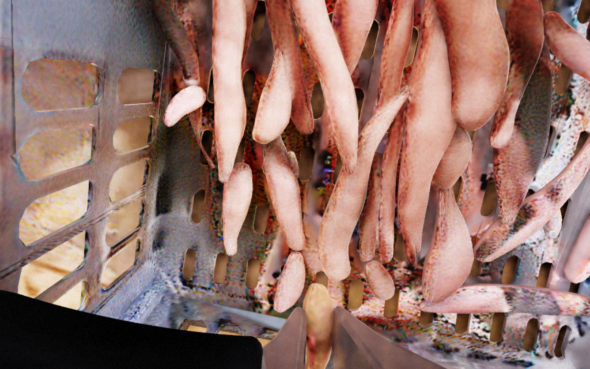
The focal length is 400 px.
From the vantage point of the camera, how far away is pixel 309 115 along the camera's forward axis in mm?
209

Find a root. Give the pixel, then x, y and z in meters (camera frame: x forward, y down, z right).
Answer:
[477,300], at (0.252, 0.073, 0.115)

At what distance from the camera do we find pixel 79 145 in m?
0.28

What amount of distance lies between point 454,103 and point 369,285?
12.0cm

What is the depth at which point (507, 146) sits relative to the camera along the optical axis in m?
0.21

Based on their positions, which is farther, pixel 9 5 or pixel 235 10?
pixel 235 10

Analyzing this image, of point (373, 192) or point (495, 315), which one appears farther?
point (495, 315)

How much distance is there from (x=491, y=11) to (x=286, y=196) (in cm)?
13.4

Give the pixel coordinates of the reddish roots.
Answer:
[375, 178]

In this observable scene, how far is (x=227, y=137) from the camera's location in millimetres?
203

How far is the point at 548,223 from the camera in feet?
0.78

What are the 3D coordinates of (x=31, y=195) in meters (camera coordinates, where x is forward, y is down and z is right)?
(0.141, 0.004, -0.093)

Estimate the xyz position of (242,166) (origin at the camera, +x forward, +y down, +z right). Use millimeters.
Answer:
(233, -11, -30)

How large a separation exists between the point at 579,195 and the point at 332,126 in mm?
172

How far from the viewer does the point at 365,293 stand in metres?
0.27

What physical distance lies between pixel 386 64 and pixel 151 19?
4.65 inches

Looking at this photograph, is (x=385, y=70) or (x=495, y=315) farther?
(x=495, y=315)

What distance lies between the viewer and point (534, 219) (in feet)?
0.73

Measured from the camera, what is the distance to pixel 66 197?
0.29 metres
